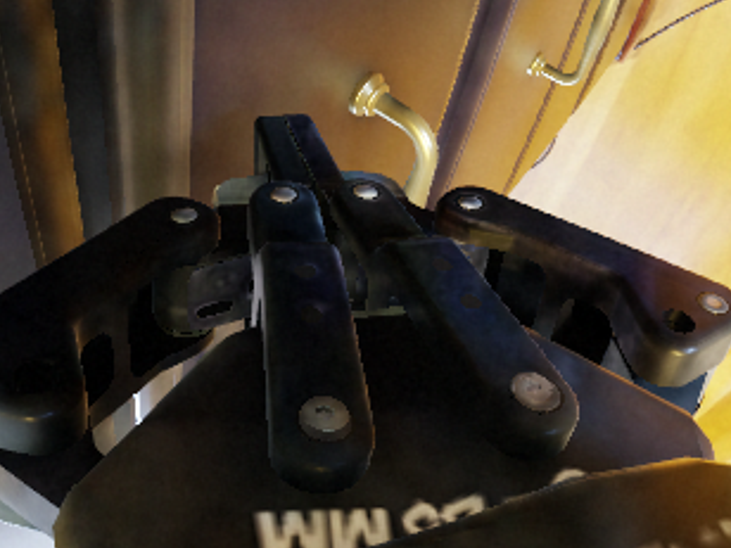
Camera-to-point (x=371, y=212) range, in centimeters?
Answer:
12.4 centimetres
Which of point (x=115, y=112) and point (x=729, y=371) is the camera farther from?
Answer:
point (x=729, y=371)
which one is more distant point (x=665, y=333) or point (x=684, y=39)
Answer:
point (x=684, y=39)
